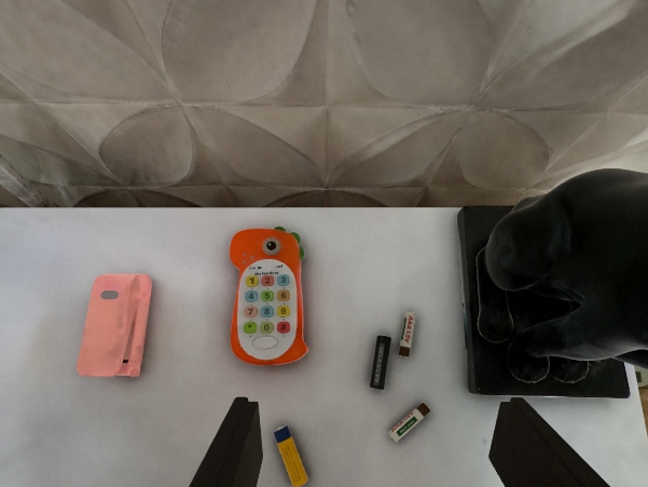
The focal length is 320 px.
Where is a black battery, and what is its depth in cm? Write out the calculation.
Pixel: (377, 383)
Opposite edges: (376, 388), (384, 334)
Size in pixels = √((384 - 376)² + (388 - 334)²) = 55 px
Actual size ≈ 4.9 cm
Distance = focal length · actual size / size in pixels = 320 · 4.9 / 55 = 28.5 cm
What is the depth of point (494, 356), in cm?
29.4
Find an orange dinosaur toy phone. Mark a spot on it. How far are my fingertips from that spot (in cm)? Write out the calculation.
Where the fingertips would meet: at (378, 431), depth ≈ 10.0 cm
Orange dinosaur toy phone: at (264, 254), depth ≈ 30.9 cm
Forward = object depth - fingertip depth = 30.9 - 10.0 = 20.9 cm
Right of the fingertips ≈ -7.6 cm
Down from the fingertips ≈ -7.9 cm
Total distance = √(forward² + right² + down²) = √(20.9² + (-7.6)² + (-7.9)²) = 23.6 cm
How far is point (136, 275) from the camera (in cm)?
29.7
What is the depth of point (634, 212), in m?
0.168
